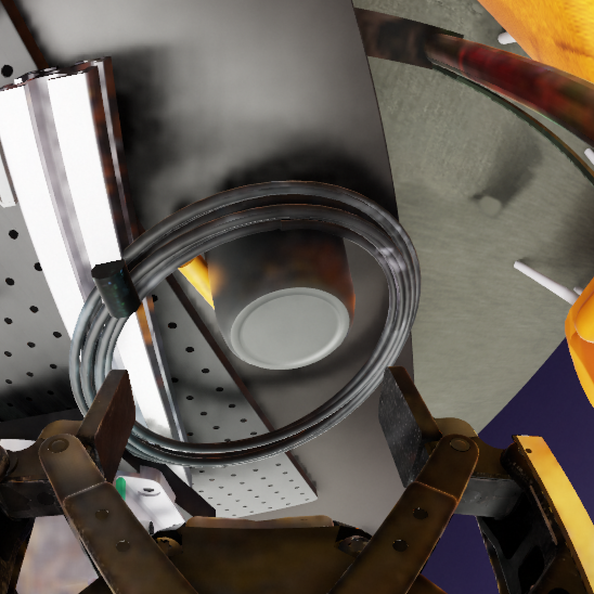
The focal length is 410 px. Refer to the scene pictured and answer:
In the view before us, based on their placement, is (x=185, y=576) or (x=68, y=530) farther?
(x=68, y=530)

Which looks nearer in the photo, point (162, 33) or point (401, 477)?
point (401, 477)

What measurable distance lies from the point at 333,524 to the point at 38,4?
220 mm

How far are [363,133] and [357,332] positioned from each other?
15.0 centimetres

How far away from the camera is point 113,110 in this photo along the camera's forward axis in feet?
0.484

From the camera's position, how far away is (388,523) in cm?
6.9

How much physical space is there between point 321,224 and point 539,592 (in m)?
0.172

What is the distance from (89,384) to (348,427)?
27.5cm

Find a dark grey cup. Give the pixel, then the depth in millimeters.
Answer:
[280, 323], 187 millimeters

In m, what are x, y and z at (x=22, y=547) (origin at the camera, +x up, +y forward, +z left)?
(-0.067, 0.078, 0.071)

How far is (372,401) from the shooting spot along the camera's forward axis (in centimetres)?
37.4

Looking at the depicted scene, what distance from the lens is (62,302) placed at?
6.76 inches

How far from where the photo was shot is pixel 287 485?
44.4 cm

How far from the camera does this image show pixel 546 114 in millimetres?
107

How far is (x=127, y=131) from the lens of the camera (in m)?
0.179

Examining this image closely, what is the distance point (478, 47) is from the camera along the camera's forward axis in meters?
0.142

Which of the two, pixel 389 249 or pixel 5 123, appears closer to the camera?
pixel 5 123

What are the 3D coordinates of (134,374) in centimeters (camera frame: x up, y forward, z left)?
(-4.3, 21.2, 8.8)
